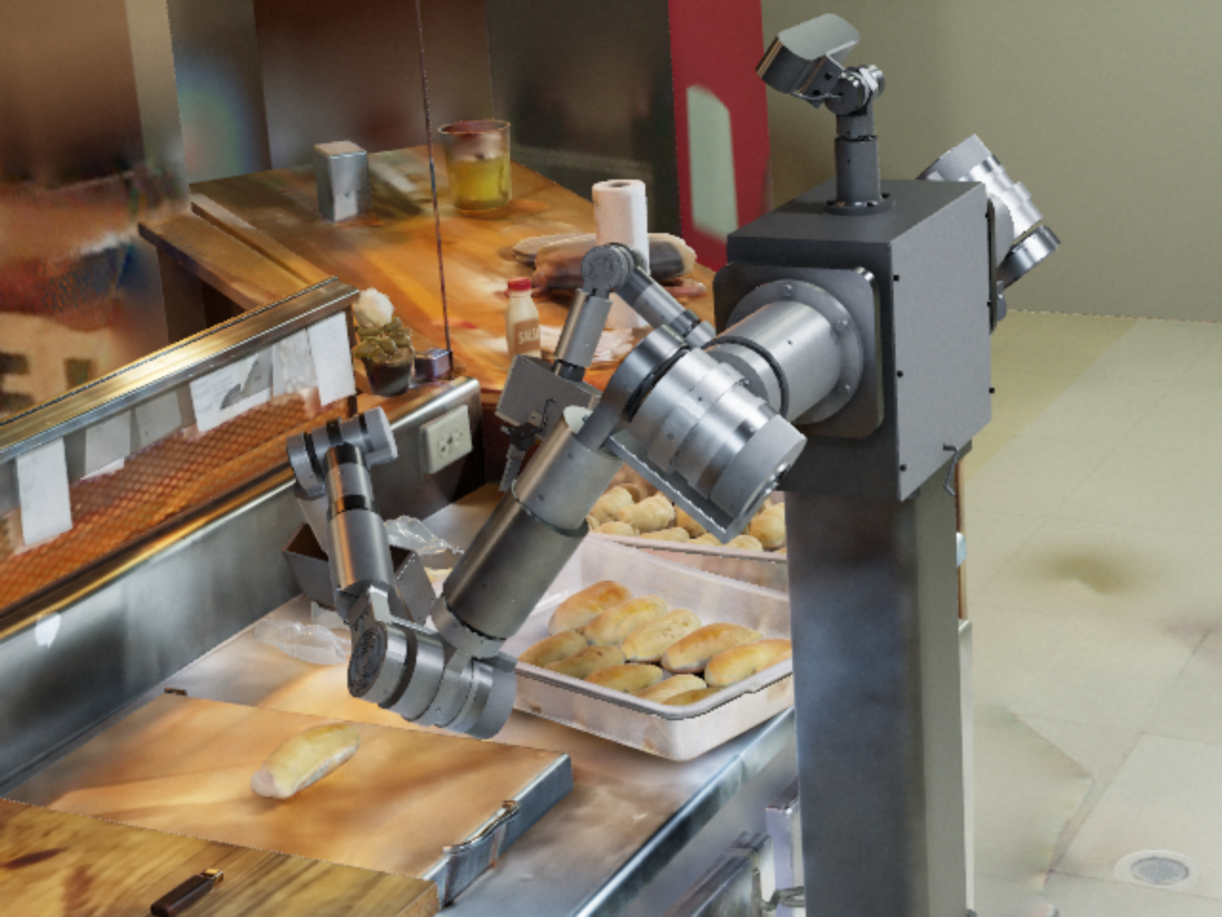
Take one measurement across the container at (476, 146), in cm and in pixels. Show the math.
True size ≈ 12.8 cm
Edge pixels: (444, 166), (509, 164)
Apparent size = √((509 − 444)² + (166 − 164)²) = 65 px
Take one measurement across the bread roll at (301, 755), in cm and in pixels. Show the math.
True size ≈ 5.8 cm
Edge pixels: (290, 735), (317, 781)
Apparent size = √((317 − 290)² + (781 − 735)²) = 53 px
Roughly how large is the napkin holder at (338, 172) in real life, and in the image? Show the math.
True size ≈ 17.3 cm
Edge pixels: (338, 141), (347, 223)
Apparent size = √((347 − 338)² + (223 − 141)²) = 82 px
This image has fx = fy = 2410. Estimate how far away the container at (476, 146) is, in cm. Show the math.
Depth = focal length × true size / apparent size = 2410 × 12.8 / 65 = 474.6 cm
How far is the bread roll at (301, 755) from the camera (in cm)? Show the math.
Depth = focal length × true size / apparent size = 2410 × 5.8 / 53 = 263.7 cm
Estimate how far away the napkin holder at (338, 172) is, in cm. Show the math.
Depth = focal length × true size / apparent size = 2410 × 17.3 / 82 = 508.5 cm
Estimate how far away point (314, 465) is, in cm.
243.1
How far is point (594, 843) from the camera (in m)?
2.470
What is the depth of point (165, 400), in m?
2.966
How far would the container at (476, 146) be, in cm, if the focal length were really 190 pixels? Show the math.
Depth = focal length × true size / apparent size = 190 × 12.8 / 65 = 37.4 cm
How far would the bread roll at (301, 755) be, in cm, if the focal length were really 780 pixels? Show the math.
Depth = focal length × true size / apparent size = 780 × 5.8 / 53 = 85.4 cm
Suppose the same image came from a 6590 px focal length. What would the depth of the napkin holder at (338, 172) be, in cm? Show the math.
Depth = focal length × true size / apparent size = 6590 × 17.3 / 82 = 1390.3 cm
